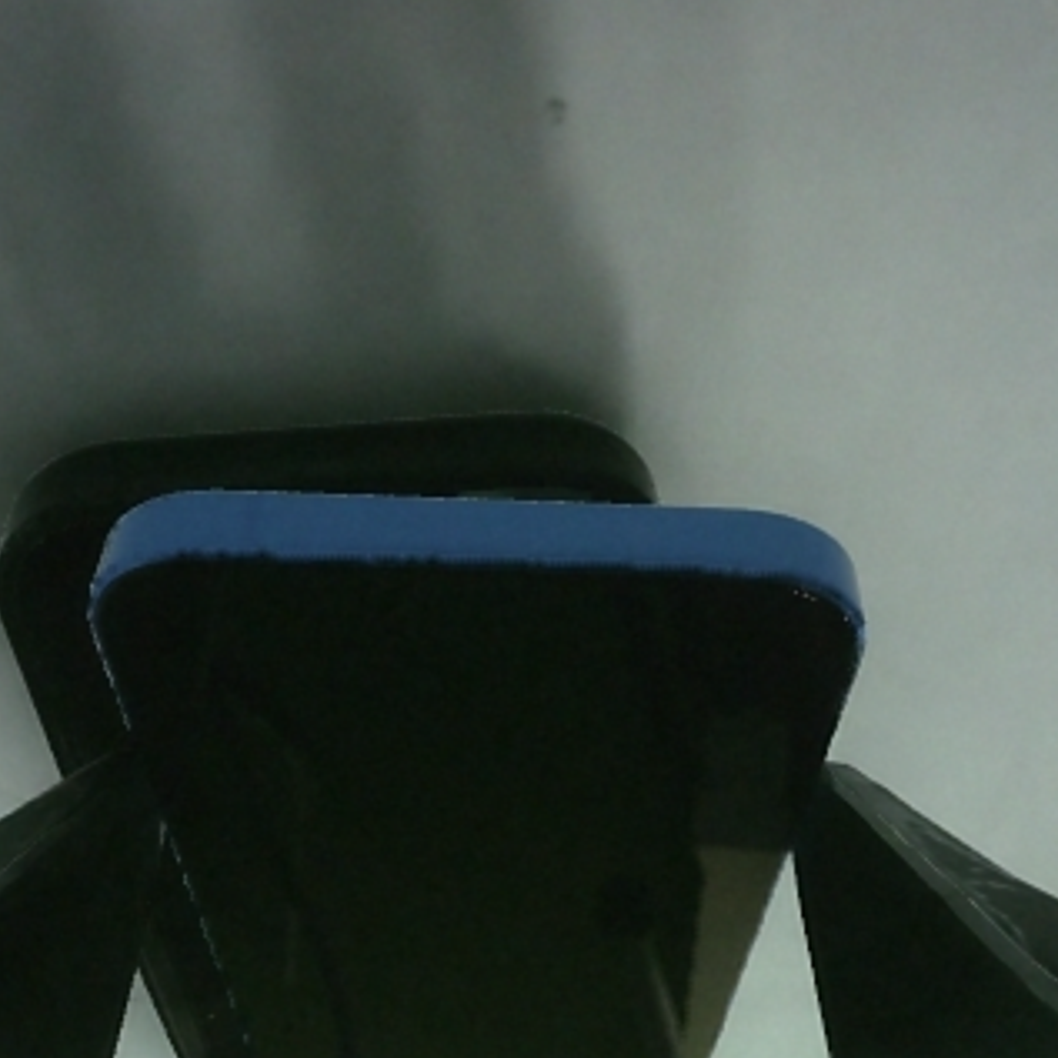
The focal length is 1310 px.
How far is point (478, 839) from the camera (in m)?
0.147
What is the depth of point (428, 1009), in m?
0.186
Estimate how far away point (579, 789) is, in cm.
13.8
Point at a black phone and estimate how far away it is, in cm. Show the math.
Pixel: (552, 752)
Edge pixels: (154, 797), (800, 820)
Apparent size = √((800 − 154)² + (820 − 797)²) = 646 px
Real size ≈ 7.0 cm
Distance from the camera = focal length × real size / apparent size = 1310 × 7.0 / 646 = 14.2 cm
